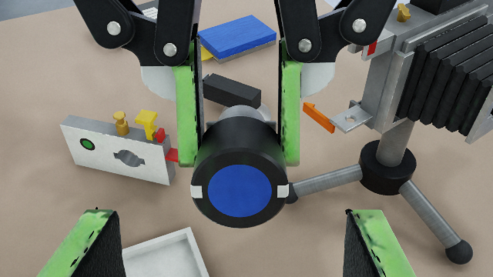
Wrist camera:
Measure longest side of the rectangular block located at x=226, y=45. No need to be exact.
10 cm
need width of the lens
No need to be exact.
3 cm
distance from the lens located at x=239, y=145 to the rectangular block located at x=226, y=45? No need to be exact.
45 cm
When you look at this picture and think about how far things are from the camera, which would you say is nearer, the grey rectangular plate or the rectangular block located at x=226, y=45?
The grey rectangular plate
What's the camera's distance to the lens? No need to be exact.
14 cm
